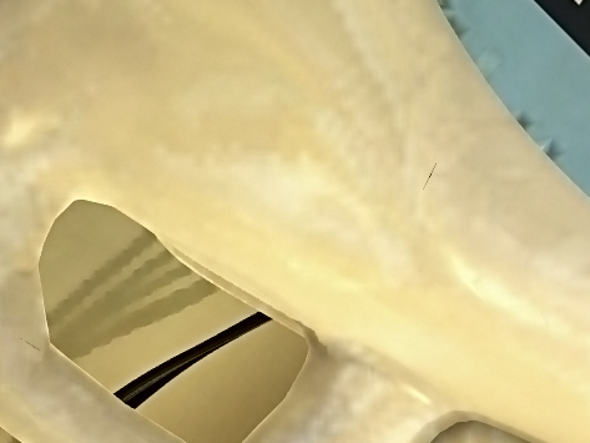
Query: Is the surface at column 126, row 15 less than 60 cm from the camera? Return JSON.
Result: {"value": true}
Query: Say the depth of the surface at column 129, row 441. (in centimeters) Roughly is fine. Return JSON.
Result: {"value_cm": 29}
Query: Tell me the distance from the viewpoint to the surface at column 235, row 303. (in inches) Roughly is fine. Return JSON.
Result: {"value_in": 22}
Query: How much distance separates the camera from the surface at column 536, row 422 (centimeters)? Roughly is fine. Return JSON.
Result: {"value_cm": 30}
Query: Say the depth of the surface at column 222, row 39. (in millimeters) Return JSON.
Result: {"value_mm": 248}
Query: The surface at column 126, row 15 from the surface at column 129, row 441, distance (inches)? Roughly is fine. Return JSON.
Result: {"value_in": 4}
